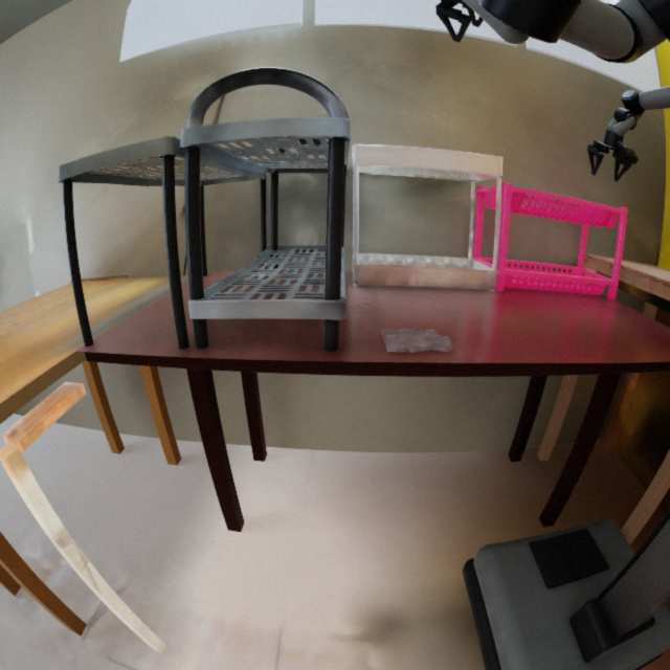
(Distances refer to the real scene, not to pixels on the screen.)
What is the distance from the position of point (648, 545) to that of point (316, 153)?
2.994 ft

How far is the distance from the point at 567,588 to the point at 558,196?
97.0 centimetres

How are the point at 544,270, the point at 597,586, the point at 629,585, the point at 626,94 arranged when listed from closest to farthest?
the point at 629,585, the point at 597,586, the point at 626,94, the point at 544,270

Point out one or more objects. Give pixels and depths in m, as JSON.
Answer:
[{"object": "pink plastic rack", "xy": [504, 230], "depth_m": 0.772}, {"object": "grey shelf", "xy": [169, 174], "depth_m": 0.384}, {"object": "grey cloth", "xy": [395, 337], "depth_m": 0.501}, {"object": "grey shoe rack", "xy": [230, 309], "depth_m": 0.446}]

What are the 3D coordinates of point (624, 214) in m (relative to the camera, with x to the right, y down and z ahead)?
(0.832, -0.348, 0.712)

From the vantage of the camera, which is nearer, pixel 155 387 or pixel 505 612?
pixel 505 612

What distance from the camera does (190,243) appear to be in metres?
0.42

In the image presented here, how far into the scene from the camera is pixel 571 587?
20.56 inches

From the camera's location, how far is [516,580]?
58.3 centimetres

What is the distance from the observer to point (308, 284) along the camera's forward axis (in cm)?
59.4

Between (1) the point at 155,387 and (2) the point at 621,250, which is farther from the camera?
(1) the point at 155,387

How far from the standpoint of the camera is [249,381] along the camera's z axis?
45.81 inches

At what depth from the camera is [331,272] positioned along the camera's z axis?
0.43 meters

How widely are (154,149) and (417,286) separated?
0.65 metres

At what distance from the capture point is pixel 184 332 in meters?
0.47

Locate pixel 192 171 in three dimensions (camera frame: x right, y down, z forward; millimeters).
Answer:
(-184, -211, 388)

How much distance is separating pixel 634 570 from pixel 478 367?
511 millimetres

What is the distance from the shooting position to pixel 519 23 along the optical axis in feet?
0.61
